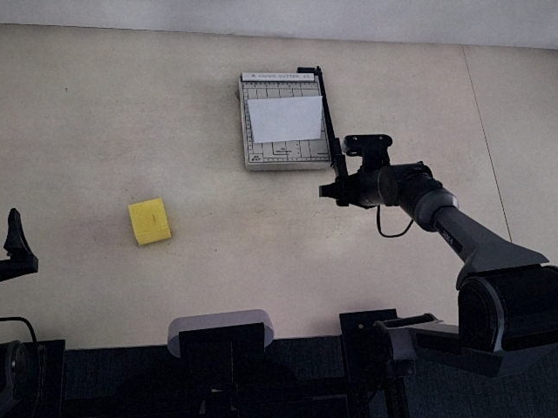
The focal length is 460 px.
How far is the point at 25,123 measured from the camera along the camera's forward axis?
3.036 ft

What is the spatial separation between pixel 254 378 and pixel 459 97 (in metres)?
0.949

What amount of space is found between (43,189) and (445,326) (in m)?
0.754

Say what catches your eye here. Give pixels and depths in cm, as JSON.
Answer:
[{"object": "grey paper cutter", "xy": [276, 86], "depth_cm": 100.6}, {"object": "white paper", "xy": [287, 118], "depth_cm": 97.6}, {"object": "black cutter handle", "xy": [340, 167], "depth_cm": 92.0}, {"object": "yellow cube", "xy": [143, 222], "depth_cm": 82.6}]

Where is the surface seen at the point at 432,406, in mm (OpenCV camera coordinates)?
(527, 676, 1572)

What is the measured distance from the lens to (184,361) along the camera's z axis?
1.238 ft

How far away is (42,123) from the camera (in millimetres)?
931

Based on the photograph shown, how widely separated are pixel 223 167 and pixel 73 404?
51.0 centimetres

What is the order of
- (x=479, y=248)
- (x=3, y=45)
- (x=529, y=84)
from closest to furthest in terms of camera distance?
(x=479, y=248) < (x=3, y=45) < (x=529, y=84)

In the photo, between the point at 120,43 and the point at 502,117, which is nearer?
the point at 120,43

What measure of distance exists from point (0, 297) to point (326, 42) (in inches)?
34.75

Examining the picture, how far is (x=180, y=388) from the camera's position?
4.273 ft

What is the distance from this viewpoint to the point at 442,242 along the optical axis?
0.965 meters

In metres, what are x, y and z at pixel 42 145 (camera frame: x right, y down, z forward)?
(-0.473, -0.126, 0.913)

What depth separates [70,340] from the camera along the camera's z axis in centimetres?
79.2

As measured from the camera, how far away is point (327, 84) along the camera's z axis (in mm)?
1071

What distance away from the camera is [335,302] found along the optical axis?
88.5 centimetres
